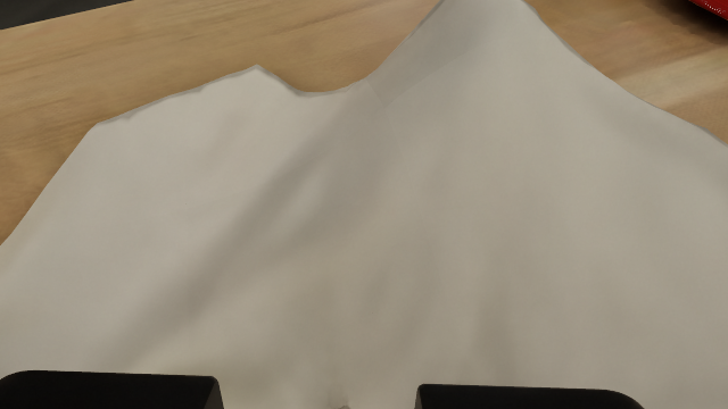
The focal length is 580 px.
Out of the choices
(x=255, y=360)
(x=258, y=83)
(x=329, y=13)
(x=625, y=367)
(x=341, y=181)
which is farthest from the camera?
(x=329, y=13)

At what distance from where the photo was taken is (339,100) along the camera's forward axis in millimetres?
249

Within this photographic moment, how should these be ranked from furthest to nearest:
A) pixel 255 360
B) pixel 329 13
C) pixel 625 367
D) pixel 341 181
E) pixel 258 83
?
pixel 329 13 > pixel 258 83 > pixel 341 181 > pixel 255 360 > pixel 625 367

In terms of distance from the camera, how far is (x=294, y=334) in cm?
18.5

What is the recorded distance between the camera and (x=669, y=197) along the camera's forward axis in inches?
7.02

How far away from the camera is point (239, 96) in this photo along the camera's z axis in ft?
0.90

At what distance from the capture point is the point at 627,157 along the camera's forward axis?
0.601 feet

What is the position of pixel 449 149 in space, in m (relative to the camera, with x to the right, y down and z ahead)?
(0.028, -0.018, 0.188)

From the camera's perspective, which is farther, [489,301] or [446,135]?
[446,135]

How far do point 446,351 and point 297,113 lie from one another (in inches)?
5.41

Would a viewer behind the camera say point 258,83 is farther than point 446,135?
Yes

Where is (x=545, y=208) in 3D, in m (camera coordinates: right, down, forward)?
(0.055, 0.001, 0.175)

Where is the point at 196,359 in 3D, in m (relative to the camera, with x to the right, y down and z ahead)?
(-0.054, 0.050, 0.188)

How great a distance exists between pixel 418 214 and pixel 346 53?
153 millimetres

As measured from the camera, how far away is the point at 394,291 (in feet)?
0.58

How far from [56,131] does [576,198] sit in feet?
0.77

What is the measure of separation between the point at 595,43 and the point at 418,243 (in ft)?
0.66

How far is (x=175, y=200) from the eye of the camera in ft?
0.78

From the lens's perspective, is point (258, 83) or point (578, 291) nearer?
point (578, 291)

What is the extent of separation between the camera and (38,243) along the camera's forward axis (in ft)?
0.74

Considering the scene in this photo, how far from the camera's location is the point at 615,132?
187 mm

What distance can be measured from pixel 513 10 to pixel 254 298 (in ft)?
0.44
